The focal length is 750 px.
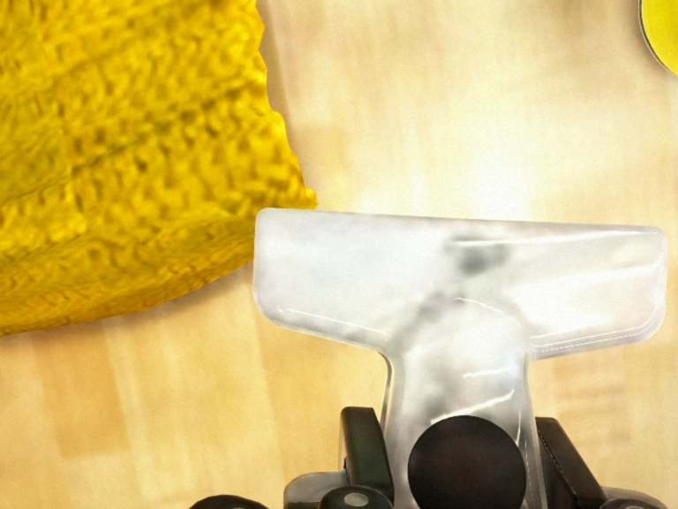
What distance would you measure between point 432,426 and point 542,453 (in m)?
0.03

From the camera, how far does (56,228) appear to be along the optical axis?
21.5cm

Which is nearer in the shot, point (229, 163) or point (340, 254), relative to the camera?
point (340, 254)

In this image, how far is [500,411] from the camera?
0.467ft

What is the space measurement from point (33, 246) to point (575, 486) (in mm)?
161

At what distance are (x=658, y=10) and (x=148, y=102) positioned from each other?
0.16 m

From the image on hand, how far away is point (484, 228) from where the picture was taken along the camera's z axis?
15.8 cm

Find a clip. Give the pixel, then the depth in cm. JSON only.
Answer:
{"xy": [528, 292], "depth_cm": 15.4}

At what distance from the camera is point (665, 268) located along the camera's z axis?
0.513ft

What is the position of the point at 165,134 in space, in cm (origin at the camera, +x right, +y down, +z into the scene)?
(-4.8, -3.3, 20.7)

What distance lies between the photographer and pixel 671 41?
0.23m

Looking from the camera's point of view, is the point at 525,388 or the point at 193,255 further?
the point at 193,255

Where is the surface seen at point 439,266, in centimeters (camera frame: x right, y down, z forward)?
(2.1, 0.2, 15.5)

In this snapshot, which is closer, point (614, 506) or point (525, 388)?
point (614, 506)

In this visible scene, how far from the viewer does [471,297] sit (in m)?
0.15

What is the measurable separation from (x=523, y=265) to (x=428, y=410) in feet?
0.12

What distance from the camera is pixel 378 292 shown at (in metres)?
0.15

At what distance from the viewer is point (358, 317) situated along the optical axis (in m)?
0.15
